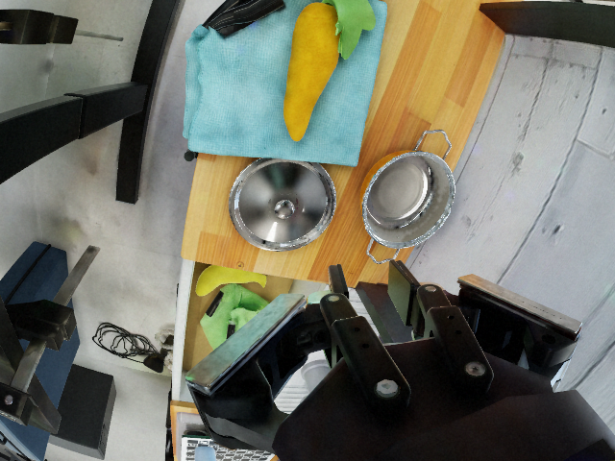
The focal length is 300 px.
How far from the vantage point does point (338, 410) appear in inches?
2.61

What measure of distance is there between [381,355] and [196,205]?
0.22 metres

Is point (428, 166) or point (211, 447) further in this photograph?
point (211, 447)

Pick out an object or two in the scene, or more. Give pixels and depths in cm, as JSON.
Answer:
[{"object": "silver container", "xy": [417, 181], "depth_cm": 28.5}, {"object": "silver pot lid", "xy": [260, 190], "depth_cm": 25.7}, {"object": "orange toy vegetable", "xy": [329, 23], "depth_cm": 16.6}]

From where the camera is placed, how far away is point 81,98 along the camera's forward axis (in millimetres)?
325

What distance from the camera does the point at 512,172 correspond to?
218 millimetres

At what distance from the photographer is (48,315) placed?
0.674 ft

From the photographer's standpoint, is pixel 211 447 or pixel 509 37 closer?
pixel 509 37

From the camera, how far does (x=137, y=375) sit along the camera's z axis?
1192mm

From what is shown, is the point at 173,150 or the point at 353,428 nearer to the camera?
the point at 353,428

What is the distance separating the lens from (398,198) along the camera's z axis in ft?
0.95

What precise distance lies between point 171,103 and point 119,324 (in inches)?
35.17

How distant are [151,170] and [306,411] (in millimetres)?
857

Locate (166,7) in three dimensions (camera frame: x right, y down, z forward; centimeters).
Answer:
(-33.8, -53.6, 51.7)

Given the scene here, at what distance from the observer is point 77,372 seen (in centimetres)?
106.8

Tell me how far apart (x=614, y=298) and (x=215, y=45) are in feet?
1.08

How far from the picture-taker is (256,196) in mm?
259

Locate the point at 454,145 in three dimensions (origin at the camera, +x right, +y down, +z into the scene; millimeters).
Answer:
(151, -88, 273)
